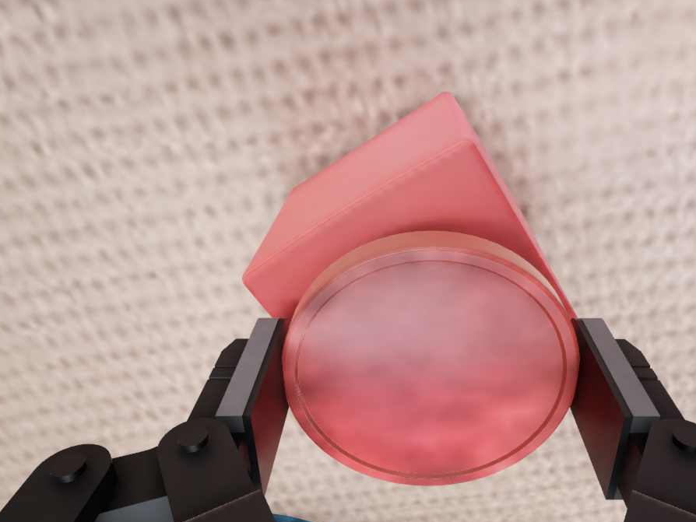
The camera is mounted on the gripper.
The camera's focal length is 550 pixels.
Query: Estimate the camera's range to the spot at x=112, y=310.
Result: 246 mm.
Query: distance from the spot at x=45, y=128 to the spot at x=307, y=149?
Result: 95 mm.
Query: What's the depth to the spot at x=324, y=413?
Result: 139 mm.
